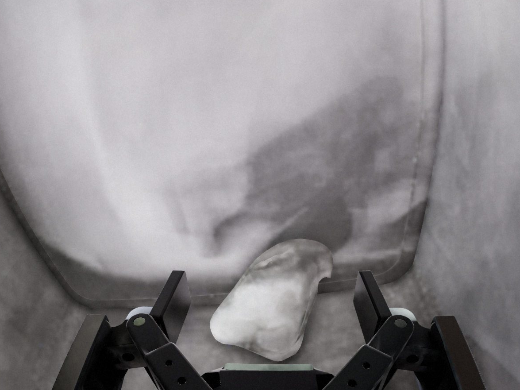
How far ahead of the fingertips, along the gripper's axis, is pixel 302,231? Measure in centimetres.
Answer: 0.7 centimetres
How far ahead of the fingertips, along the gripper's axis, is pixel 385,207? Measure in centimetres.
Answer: 0.6 centimetres
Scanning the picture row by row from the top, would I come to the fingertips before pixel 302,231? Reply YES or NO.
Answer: NO
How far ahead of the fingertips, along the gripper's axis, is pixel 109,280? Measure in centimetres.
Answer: 1.0 centimetres
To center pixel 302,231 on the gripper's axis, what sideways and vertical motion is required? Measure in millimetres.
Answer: right 17 millimetres, up 22 millimetres
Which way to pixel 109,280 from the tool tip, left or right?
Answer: left
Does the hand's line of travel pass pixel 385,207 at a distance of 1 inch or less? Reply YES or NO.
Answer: NO
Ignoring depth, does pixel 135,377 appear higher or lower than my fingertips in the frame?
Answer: lower
